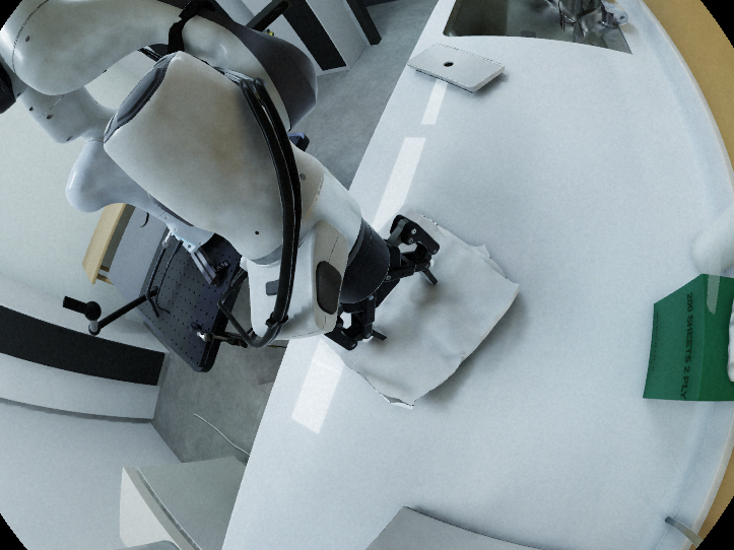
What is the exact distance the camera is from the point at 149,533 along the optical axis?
566 mm

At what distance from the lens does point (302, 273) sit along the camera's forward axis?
7.08 inches

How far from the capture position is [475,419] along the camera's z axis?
297 mm

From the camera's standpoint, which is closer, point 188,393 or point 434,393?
point 434,393

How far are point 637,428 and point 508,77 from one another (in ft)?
1.92

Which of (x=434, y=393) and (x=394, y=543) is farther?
(x=434, y=393)

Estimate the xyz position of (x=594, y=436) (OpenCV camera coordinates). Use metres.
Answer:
(0.254, 0.180, 0.231)

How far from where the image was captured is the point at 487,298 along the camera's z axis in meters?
0.31

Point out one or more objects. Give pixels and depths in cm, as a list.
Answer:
- drip tray [468,71]: 43.8 cm
- green tissue box [695,319]: 15.0 cm

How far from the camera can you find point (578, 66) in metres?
0.38

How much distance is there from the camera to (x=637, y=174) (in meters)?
0.29

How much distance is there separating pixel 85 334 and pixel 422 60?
213.3 cm

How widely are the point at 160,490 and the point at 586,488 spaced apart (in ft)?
4.15

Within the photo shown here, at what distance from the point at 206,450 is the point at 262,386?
0.67 meters

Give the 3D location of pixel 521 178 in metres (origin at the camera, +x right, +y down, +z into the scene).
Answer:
(0.216, -0.134, 0.365)

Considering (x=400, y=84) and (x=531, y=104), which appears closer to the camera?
(x=531, y=104)

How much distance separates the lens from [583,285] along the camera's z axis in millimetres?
292

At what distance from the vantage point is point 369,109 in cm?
180.8
